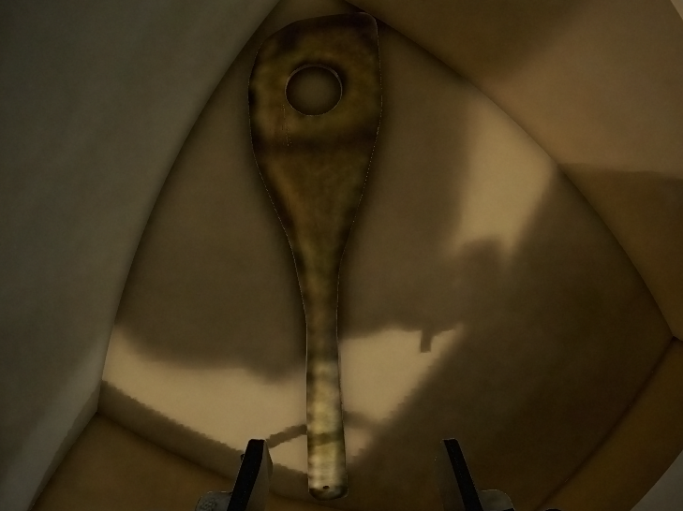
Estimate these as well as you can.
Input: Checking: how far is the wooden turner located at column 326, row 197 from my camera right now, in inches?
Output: 5.3
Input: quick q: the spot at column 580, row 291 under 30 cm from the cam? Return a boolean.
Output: True
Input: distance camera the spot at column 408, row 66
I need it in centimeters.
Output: 13.4
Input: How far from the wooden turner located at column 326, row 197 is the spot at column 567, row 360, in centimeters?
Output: 21.1
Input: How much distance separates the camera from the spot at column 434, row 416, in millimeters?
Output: 185
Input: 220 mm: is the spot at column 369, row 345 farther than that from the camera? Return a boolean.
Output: False
